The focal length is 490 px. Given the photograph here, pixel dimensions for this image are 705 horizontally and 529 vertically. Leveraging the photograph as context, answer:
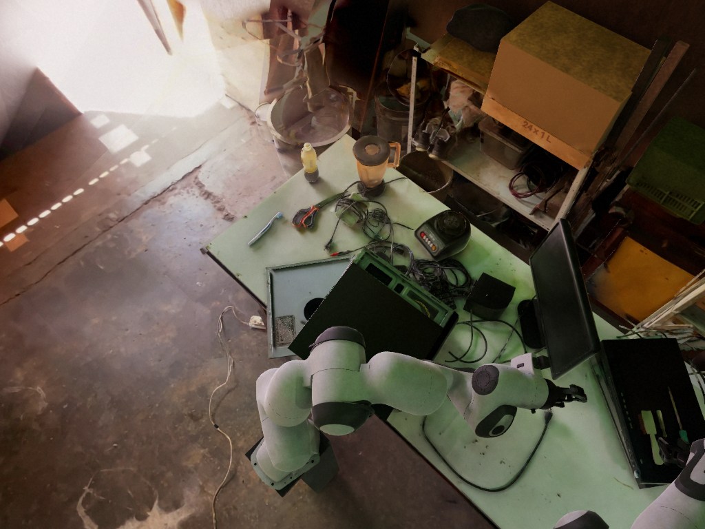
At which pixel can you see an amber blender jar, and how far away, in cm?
[372, 182], 194.5 cm

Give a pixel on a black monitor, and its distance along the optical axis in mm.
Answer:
(561, 328), 1513 mm

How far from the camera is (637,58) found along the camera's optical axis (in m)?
1.794

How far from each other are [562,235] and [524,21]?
93.3 cm

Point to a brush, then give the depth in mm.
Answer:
(644, 418), 1456 mm

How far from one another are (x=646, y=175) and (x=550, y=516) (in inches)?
52.09

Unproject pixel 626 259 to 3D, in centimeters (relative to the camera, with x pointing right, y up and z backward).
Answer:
(123.3, 2.3, -222.9)

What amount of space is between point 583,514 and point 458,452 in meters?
0.659

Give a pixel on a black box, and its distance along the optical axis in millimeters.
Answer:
(488,285), 1707 millimeters

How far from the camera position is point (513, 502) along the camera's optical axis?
1.465 meters

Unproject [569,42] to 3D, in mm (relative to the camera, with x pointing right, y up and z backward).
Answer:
(809, 827, -1844)

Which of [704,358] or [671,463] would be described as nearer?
[671,463]

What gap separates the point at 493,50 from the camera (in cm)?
209.1

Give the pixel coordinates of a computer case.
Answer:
(416, 294)

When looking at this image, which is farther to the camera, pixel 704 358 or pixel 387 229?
pixel 704 358

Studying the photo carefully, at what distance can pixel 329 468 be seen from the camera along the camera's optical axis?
1.964m

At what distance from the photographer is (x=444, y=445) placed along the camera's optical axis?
5.073ft

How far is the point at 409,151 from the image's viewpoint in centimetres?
280.9

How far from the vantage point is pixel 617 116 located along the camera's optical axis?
180.7 cm

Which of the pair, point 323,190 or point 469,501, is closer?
point 469,501

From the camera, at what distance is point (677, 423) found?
147.4cm

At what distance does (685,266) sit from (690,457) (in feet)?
4.015

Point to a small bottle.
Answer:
(308,164)
